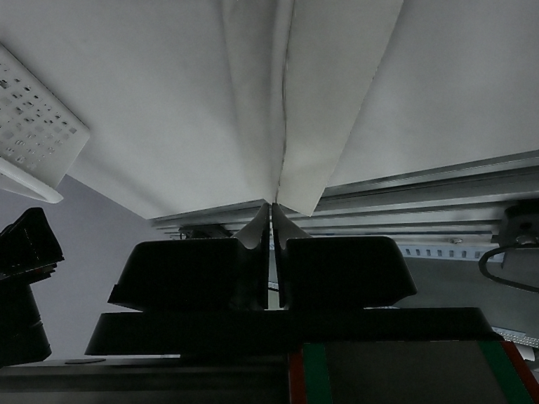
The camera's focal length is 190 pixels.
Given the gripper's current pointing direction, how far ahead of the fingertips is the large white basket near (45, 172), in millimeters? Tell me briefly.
About 77 mm along the axis.
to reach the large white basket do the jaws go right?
no
